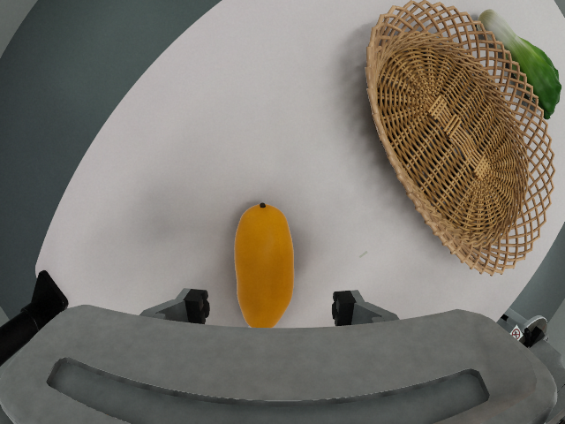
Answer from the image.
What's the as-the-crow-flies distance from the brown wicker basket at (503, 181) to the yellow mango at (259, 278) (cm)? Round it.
32
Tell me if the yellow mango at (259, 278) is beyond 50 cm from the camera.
No.
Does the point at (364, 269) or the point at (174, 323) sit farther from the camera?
point at (364, 269)
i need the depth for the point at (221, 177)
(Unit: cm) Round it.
23
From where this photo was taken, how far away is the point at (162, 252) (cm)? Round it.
24
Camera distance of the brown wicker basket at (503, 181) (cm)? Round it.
23
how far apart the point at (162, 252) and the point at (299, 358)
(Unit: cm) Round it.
22
